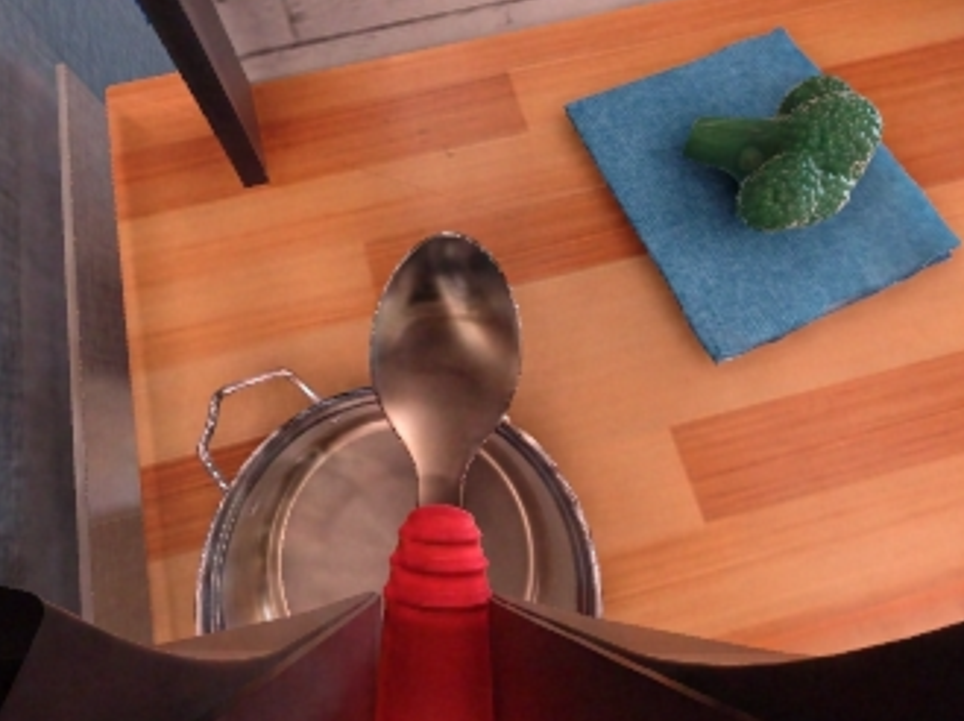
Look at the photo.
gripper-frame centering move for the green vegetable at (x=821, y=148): right by 118mm, up by 90mm
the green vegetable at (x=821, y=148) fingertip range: 167mm
